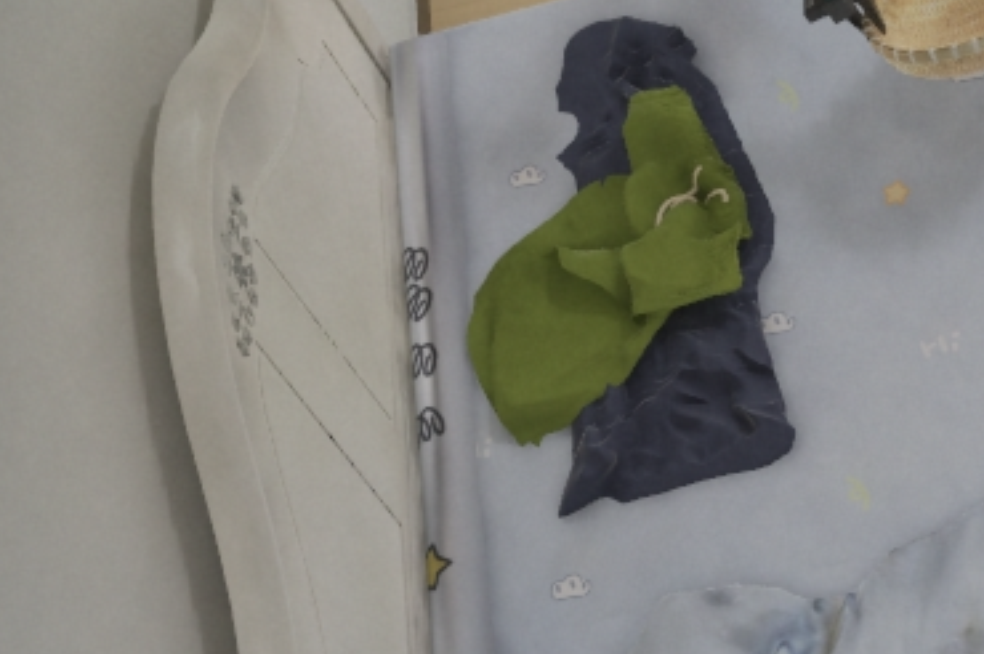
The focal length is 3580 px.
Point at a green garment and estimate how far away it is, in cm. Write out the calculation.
Pixel: (522, 338)
Opposite edges: (473, 364), (722, 161)
Span in pixels = √((722 − 473)² + (364 − 161)²) = 321 px
Actual span ≈ 41.5 cm
Distance = focal length × actual span / span in pixels = 3580 × 41.5 / 321 = 462.8 cm
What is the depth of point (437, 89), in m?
4.87
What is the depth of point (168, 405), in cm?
400.0
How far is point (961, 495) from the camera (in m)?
4.34
